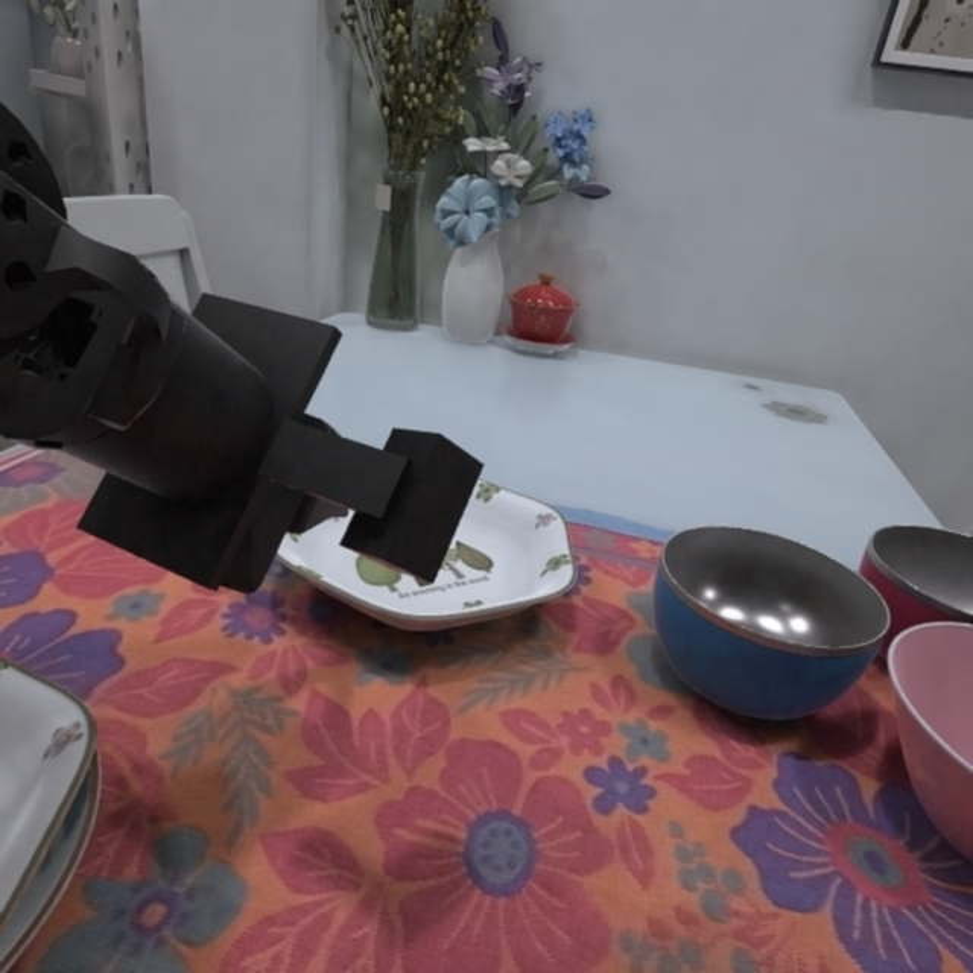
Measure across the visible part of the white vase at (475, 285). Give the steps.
Actual size ≈ 8.9 cm
Edge pixels: (443, 285), (503, 285)
Apparent size = 503 − 443 = 60 px
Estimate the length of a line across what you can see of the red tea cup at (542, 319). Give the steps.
Actual size ≈ 8.8 cm
Edge pixels: (511, 315), (569, 323)
Apparent size = √((569 − 511)² + (323 − 315)²) = 59 px
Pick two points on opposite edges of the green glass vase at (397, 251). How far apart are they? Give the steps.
Actual size ≈ 22.6 cm
Edge pixels: (391, 331), (404, 170)
Apparent size = √((404 − 391)² + (331 − 170)²) = 162 px
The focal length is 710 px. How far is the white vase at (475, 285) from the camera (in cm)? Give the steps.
Distance = focal length × actual size / apparent size = 710 × 8.9 / 60 = 105.3 cm
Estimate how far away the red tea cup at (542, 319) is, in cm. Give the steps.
Distance = focal length × actual size / apparent size = 710 × 8.8 / 59 = 105.9 cm
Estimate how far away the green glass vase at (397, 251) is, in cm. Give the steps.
Distance = focal length × actual size / apparent size = 710 × 22.6 / 162 = 99.0 cm
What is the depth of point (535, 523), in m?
0.50
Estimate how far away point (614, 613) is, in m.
0.46
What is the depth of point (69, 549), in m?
0.45
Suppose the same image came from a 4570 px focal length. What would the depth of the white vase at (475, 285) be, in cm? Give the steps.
Distance = focal length × actual size / apparent size = 4570 × 8.9 / 60 = 677.9 cm
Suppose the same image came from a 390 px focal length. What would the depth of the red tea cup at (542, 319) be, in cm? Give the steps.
Distance = focal length × actual size / apparent size = 390 × 8.8 / 59 = 58.2 cm
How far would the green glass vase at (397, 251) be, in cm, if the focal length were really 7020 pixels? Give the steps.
Distance = focal length × actual size / apparent size = 7020 × 22.6 / 162 = 979.3 cm
